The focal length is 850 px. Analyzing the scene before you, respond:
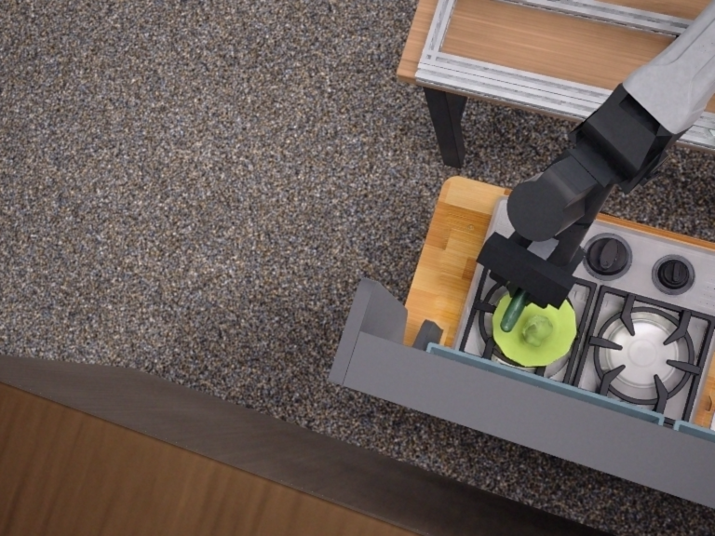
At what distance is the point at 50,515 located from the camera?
875 millimetres

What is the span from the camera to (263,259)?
1.675m

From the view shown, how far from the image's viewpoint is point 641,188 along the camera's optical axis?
5.145 feet

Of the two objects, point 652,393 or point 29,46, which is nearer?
point 652,393

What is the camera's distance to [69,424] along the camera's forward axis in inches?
34.95

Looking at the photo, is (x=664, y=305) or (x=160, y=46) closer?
(x=664, y=305)

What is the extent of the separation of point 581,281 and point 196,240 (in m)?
0.910

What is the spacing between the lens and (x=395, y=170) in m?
1.657

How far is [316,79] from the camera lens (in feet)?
5.633

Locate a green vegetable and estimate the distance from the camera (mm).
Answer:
[535,323], 979 mm

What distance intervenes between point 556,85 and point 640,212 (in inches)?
22.58

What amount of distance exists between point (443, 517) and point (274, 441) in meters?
0.315

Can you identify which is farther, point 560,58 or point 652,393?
point 560,58

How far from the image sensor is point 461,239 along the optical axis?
3.530 feet

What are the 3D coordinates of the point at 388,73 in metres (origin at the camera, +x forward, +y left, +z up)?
(1.691, -0.062, 0.387)

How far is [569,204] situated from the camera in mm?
749

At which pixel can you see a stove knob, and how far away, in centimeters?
[672,276], 99.1 centimeters

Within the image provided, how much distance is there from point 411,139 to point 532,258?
89.9 cm

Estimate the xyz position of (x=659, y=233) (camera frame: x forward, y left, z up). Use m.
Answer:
(1.034, -0.369, 0.043)
